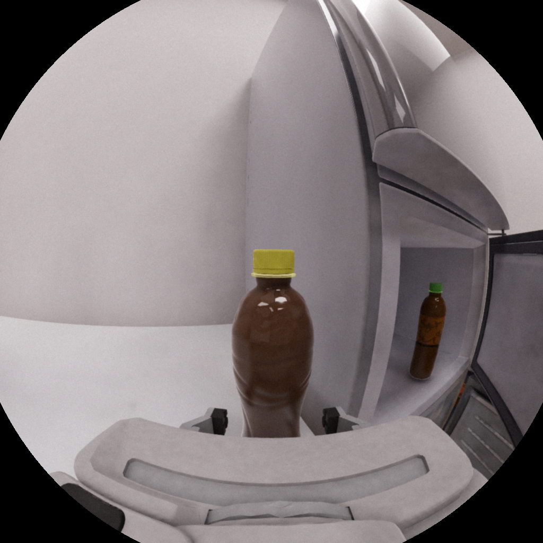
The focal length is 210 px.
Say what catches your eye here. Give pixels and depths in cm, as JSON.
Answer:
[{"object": "fridge", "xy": [441, 150], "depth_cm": 10.2}, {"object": "amber drink bottle", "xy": [435, 303], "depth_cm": 32.2}, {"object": "dark brown drink bottle", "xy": [282, 387], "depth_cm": 12.6}]

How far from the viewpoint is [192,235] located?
23.49 inches

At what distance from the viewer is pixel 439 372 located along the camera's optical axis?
1.124ft

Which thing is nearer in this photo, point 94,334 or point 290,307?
point 290,307

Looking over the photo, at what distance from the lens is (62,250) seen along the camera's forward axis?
1.440ft

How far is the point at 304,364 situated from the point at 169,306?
22.47 inches

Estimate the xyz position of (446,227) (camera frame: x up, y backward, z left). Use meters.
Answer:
(0.064, -0.224, -0.256)

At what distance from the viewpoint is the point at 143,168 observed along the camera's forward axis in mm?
519

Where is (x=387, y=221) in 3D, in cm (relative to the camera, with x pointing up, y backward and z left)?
(4.8, -17.5, -11.2)

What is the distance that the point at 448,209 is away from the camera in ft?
0.748

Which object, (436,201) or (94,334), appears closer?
(436,201)

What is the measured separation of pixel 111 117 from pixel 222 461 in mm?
928

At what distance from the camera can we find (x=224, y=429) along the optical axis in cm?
12.4

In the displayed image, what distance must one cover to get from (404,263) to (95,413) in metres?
0.845

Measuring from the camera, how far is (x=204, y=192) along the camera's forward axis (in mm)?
595

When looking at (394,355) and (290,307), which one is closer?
(290,307)

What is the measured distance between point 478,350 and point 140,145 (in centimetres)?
117.7

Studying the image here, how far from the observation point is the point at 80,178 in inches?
17.20
